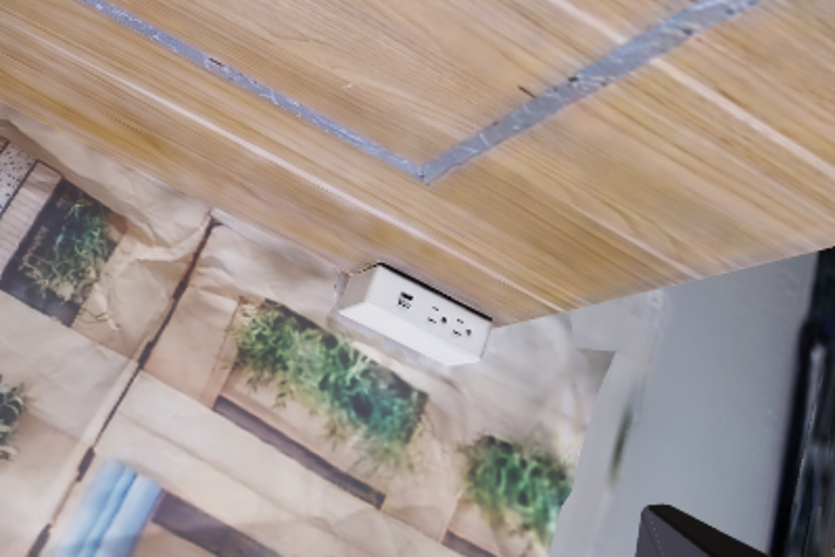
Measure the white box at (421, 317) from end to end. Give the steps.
True span ≈ 15.3 cm
Edge pixels: (348, 281), (484, 348)
Span in pixels = sqrt((484 - 348)^2 + (348 - 281)^2) = 152 px
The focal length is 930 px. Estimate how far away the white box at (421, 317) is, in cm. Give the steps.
Depth = focal length * true span / span in pixels = 930 * 15.3 / 152 = 93.6 cm
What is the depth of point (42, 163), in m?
0.90
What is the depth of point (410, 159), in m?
0.72
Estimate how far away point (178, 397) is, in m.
0.87
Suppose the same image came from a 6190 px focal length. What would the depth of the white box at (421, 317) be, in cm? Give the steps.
Depth = focal length * true span / span in pixels = 6190 * 15.3 / 152 = 623.1 cm
